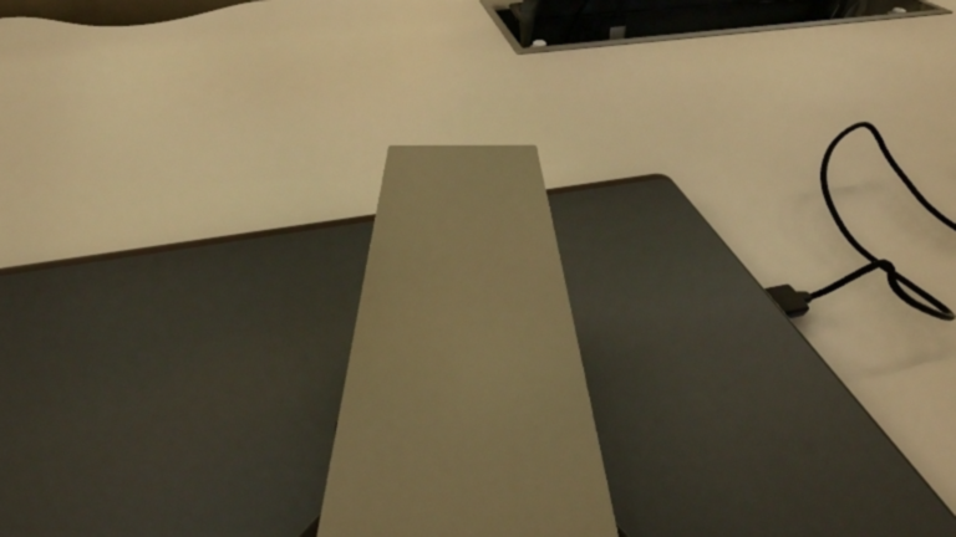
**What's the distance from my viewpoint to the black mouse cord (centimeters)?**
Estimated at 19.0 cm.

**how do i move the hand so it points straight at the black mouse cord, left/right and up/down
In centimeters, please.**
20.4 cm to the right and 0.0 cm up, roughly.

